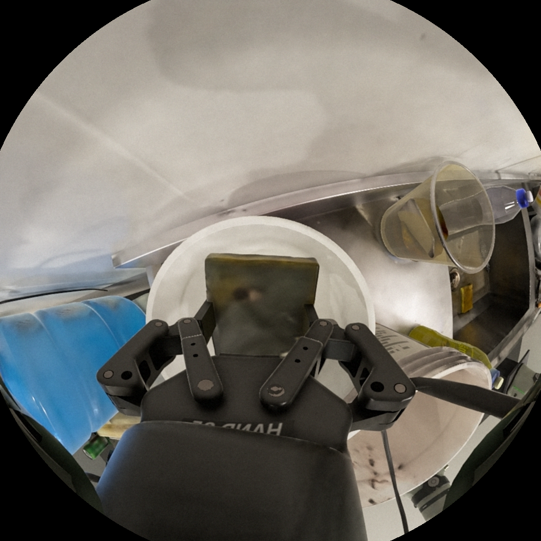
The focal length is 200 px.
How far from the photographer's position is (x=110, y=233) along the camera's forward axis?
16.3cm

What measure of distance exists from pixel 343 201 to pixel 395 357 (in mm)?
209

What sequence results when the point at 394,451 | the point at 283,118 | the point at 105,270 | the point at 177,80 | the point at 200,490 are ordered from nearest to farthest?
the point at 200,490 → the point at 177,80 → the point at 283,118 → the point at 394,451 → the point at 105,270

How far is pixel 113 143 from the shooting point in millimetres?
64

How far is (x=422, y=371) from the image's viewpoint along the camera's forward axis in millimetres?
114

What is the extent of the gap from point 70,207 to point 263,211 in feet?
0.640

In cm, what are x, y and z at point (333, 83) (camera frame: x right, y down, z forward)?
(3.0, -9.1, 6.6)

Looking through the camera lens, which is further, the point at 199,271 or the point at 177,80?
the point at 199,271

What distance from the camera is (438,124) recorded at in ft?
0.319

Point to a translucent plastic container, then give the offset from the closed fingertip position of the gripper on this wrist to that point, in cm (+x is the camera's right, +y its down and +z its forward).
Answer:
(466, 223), offset (31.2, -10.0, 4.1)

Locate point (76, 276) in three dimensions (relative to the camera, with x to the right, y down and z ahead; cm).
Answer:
(-35.0, 1.1, 24.9)

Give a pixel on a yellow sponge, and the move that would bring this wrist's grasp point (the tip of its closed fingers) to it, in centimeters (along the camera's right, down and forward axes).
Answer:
[467, 300], offset (79.3, 9.1, 37.2)

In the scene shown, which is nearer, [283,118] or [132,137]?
[132,137]

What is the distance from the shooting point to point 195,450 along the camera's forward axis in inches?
0.99

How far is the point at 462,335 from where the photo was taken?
0.480 m

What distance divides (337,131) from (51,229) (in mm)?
235

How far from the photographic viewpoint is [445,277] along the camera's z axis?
319mm

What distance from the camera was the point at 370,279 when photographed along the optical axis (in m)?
0.324

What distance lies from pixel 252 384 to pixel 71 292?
605 mm
